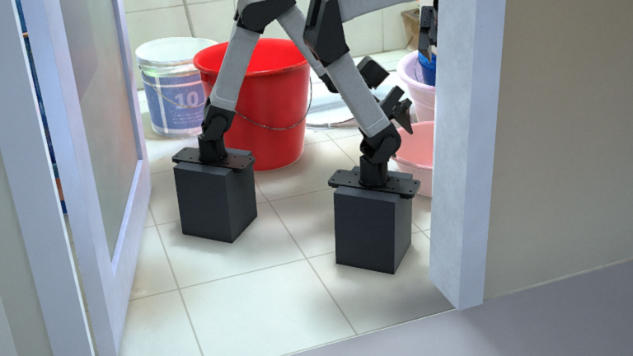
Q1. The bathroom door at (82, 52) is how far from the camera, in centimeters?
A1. Roughly 142 centimeters

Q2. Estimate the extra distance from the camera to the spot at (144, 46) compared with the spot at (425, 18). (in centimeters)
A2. Roughly 78 centimeters

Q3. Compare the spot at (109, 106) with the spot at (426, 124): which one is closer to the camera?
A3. The spot at (109, 106)

